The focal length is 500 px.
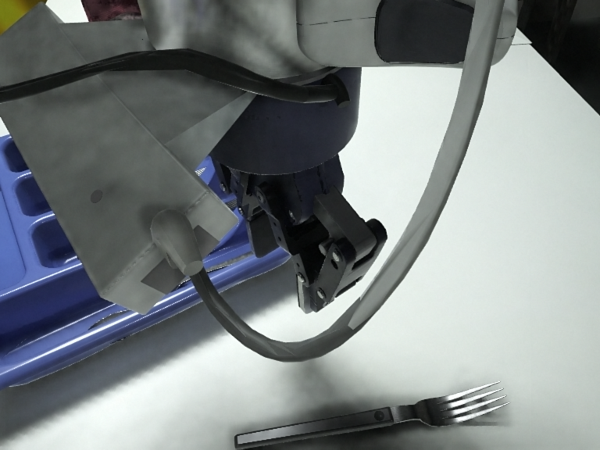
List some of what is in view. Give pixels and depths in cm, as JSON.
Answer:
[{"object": "cutlery", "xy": [359, 419], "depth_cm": 34.6}]

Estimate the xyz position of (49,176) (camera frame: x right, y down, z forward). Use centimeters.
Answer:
(-7.4, -1.4, 14.7)

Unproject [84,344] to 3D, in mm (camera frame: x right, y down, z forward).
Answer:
(-151, 83, 347)

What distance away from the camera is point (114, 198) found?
13.4cm

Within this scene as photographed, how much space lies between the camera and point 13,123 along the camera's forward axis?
6.47 inches

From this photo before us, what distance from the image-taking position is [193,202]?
4.92 inches

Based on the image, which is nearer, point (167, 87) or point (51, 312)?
point (167, 87)

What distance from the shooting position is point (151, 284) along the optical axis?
13.2 centimetres

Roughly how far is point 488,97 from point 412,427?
45.9 cm

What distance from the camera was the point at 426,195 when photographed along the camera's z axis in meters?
0.09

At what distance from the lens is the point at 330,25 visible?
149mm

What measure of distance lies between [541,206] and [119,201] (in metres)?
0.48

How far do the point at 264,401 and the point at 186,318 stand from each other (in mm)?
99

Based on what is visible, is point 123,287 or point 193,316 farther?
point 193,316

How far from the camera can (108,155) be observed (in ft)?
0.46

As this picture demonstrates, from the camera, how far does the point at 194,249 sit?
0.12 meters

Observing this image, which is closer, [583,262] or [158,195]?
[158,195]

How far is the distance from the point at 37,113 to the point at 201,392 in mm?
264
